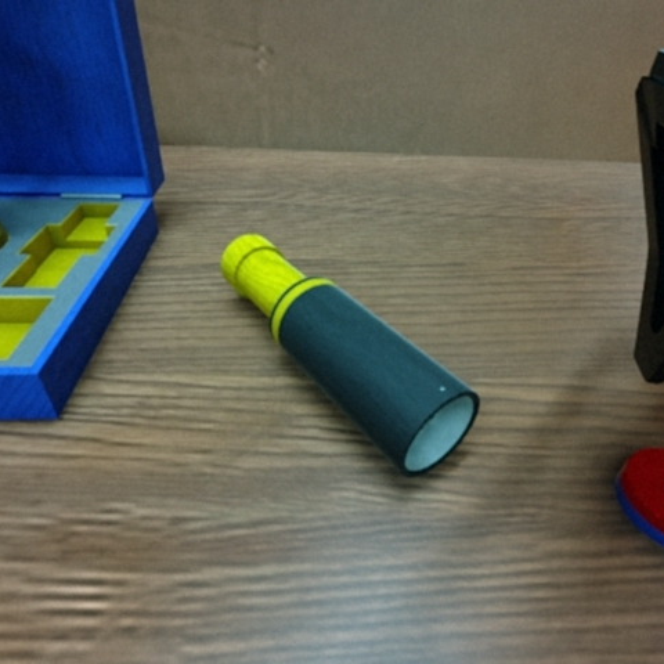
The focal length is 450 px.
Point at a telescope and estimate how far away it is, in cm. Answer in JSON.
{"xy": [414, 419], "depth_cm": 15.1}
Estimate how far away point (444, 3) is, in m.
0.44
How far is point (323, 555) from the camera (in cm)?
14.9
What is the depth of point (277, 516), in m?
0.16
